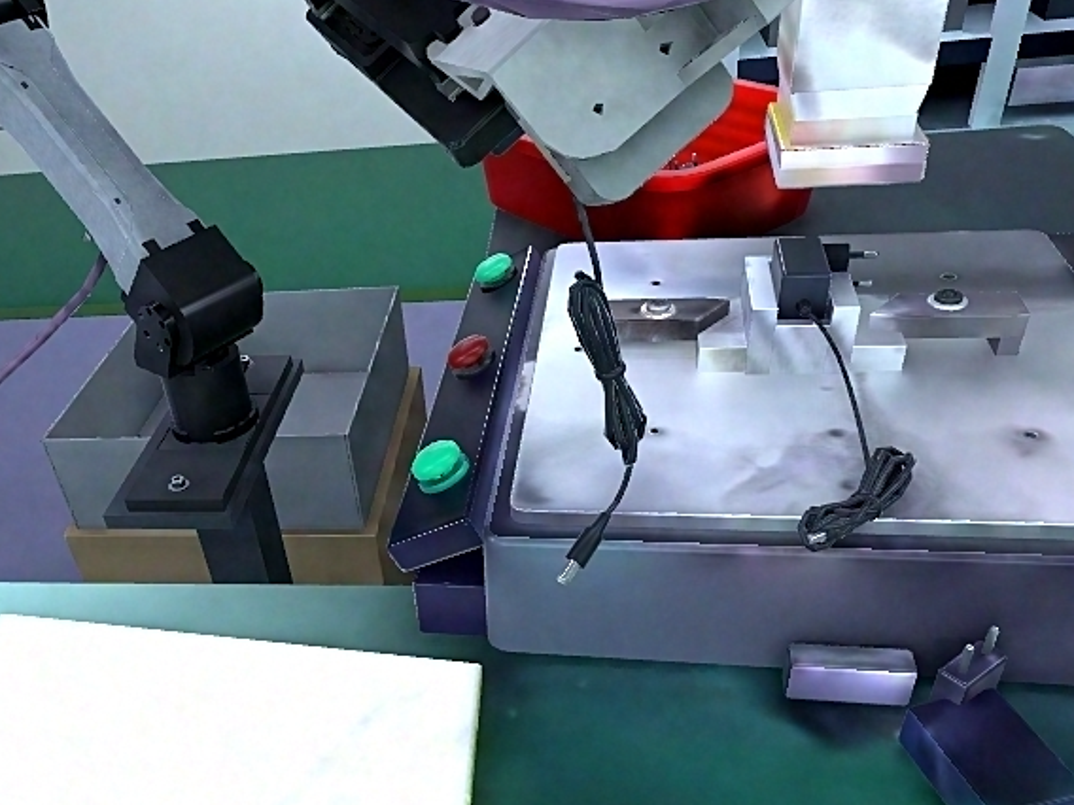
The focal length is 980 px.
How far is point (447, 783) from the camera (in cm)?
49.0
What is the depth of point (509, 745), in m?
0.51
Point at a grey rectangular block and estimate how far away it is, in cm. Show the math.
Position in the image: (857, 677)
Endpoints: (847, 702), (851, 646)
Size in pixels = √((851 − 847)² + (702 − 646)²) = 56 px
Physical size ≈ 2.9 cm
Depth = focal length × physical size ÷ size in pixels = 980 × 2.9 ÷ 56 = 50.8 cm
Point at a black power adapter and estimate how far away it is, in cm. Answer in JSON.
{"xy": [800, 297], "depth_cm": 56.5}
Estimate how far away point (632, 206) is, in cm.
88.9
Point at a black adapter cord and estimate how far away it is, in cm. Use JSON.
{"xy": [838, 514], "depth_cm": 46.1}
